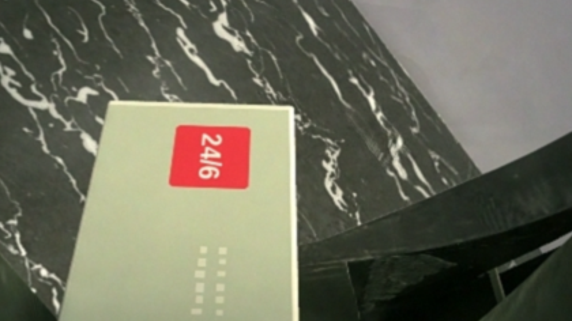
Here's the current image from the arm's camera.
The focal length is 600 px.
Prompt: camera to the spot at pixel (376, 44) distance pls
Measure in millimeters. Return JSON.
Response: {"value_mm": 650}

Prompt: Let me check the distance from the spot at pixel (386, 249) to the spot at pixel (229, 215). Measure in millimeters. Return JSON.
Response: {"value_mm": 86}

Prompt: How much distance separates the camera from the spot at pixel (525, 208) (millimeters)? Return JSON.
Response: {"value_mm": 165}

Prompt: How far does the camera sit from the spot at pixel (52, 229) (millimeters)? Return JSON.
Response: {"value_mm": 288}

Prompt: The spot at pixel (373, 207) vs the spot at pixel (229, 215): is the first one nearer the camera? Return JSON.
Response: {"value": false}

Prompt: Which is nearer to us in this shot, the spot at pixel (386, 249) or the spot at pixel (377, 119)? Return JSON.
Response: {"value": "spot at pixel (386, 249)"}

